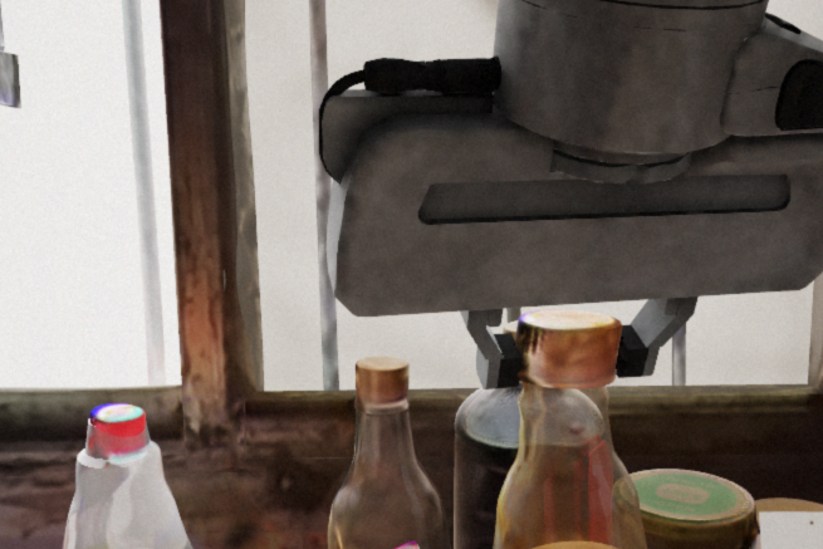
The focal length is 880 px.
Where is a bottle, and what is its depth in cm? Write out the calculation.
Pixel: (130, 530)
Endpoints: (64, 537), (186, 537)
Size in the image = 186 - 64 = 122 px
Actual size ≈ 6.5 cm
Distance from the camera = focal length * actual size / size in the image = 880 * 6.5 / 122 = 46.9 cm
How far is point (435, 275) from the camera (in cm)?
31.6
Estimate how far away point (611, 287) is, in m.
0.336
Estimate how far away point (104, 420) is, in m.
0.478
